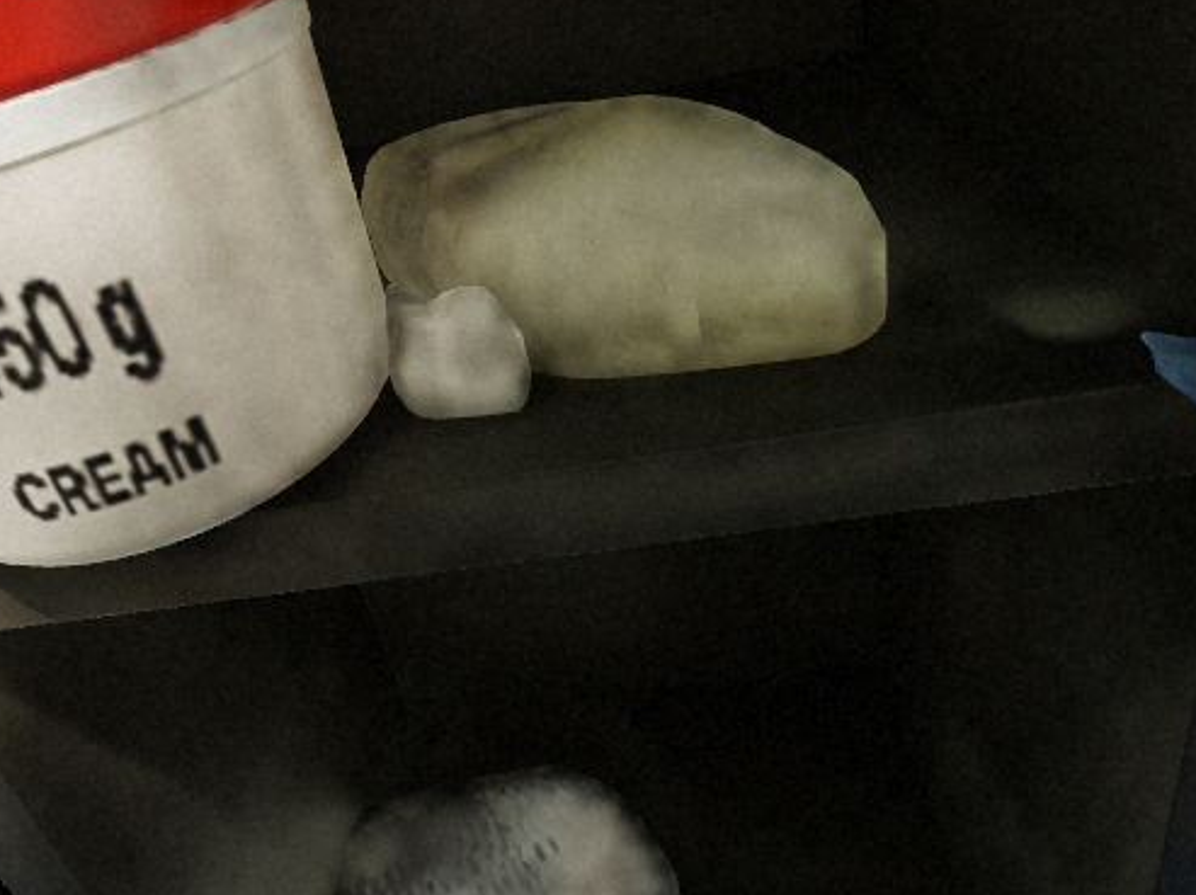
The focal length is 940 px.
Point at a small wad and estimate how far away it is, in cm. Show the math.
Location: (428, 372)
Opposite edges: (391, 351), (526, 351)
Span in the image = 526 − 391 = 135 px
Real span ≈ 2.5 cm
Depth = focal length × real span ÷ span in the image = 940 × 2.5 ÷ 135 = 17.4 cm
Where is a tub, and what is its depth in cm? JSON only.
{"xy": [151, 93], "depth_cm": 12.6}
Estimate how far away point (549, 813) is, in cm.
36.7
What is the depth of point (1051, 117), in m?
0.19
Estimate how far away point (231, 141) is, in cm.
13.7
